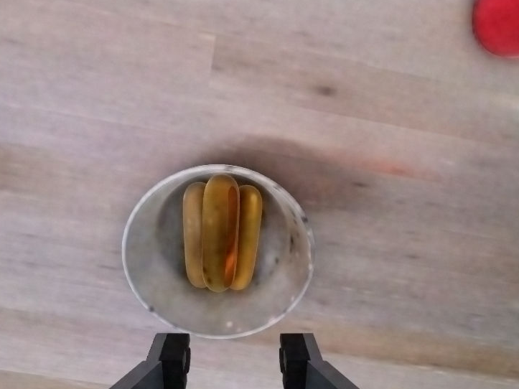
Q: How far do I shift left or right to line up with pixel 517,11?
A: 14 cm right
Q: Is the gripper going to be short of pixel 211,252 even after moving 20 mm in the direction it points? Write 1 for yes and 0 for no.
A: 1
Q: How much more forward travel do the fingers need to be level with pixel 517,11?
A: 5 cm
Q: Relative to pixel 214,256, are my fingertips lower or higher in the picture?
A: lower
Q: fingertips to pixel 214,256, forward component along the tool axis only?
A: 4 cm
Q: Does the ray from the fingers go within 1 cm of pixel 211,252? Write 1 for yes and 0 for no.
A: 0
